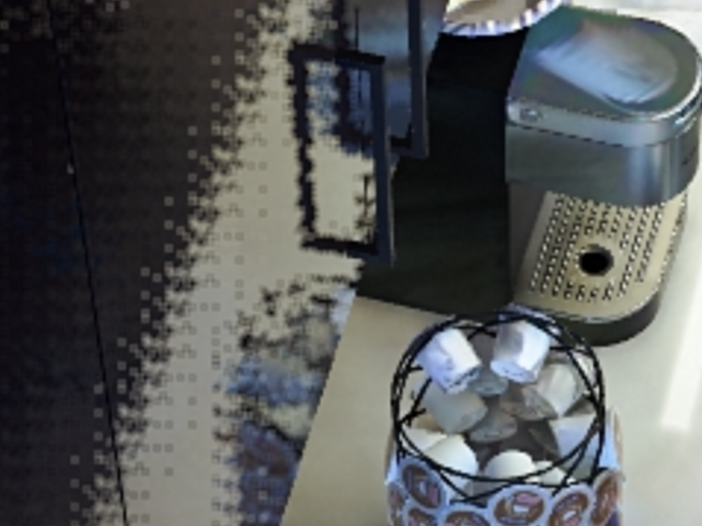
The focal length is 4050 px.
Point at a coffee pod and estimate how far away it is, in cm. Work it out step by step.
Pixel: (568, 383)
Endpoints: (530, 408), (574, 364)
Span in pixels = sqrt((574 - 530)^2 + (408 - 364)^2) = 62 px
True span: about 5.1 cm
Distance from the camera = focal length * true span / span in pixels = 4050 * 5.1 / 62 = 333.1 cm
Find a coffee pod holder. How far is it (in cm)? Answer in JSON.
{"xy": [471, 492], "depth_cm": 306.7}
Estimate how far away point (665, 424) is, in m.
3.37
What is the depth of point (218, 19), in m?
2.18
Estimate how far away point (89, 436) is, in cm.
206.4
